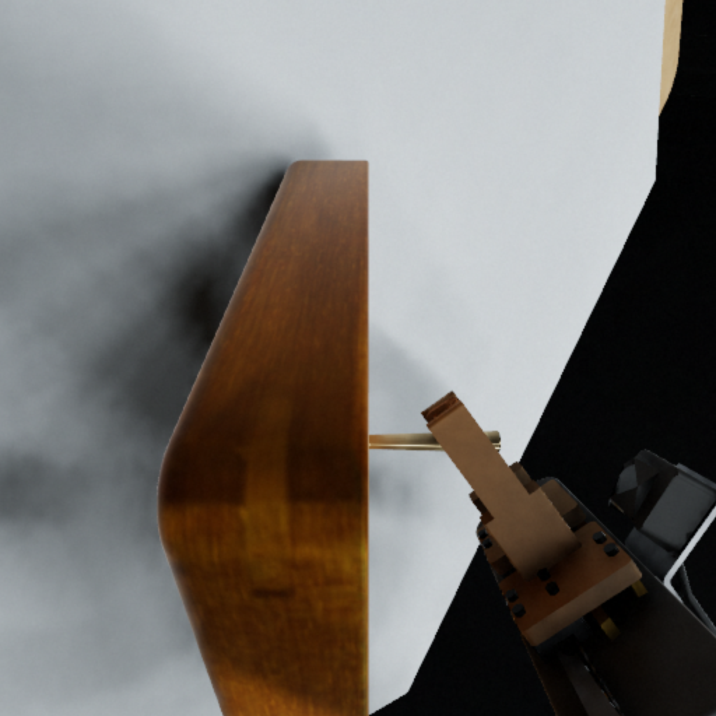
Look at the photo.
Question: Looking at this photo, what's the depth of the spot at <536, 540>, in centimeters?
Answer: 16.7 centimeters

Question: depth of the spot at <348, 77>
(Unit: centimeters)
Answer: 15.6 centimeters

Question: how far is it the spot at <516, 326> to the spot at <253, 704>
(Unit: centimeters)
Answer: 29.9 centimeters

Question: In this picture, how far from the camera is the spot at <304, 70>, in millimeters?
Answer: 143 millimeters

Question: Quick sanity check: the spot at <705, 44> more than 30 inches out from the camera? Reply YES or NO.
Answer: YES

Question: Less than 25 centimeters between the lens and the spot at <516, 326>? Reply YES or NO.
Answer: NO

